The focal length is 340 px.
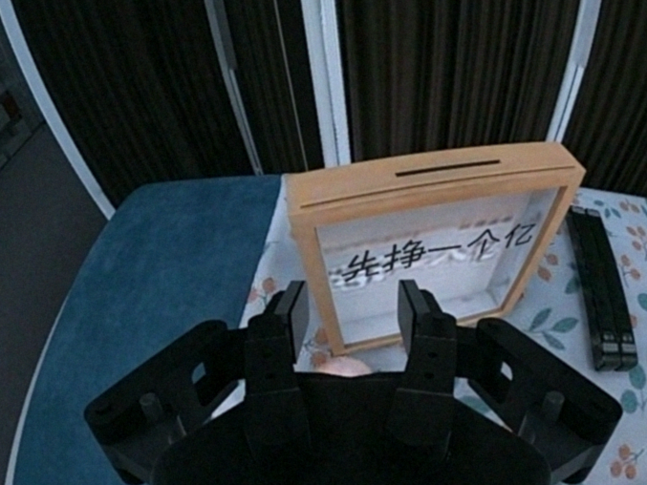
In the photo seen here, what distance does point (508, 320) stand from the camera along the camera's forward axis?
1.169 ft

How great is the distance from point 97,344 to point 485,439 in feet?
1.762

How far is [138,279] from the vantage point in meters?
0.489

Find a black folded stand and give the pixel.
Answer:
(612, 301)

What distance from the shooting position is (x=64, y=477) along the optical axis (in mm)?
287

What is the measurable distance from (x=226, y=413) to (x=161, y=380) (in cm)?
2.4

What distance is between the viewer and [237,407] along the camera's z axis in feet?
0.235

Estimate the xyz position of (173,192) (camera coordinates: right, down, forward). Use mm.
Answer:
(-297, -101, 622)

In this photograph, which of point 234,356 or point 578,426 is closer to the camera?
point 578,426

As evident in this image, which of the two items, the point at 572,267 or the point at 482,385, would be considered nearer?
the point at 482,385

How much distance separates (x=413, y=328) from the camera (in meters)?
0.116

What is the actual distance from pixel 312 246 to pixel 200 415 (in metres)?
0.143

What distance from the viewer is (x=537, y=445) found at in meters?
0.056

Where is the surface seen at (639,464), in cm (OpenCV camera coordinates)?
(35.3, 24.8, 19.7)

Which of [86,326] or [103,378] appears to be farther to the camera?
[86,326]

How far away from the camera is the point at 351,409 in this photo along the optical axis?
69mm

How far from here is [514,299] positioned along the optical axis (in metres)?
0.333

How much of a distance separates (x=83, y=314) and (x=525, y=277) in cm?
63.5
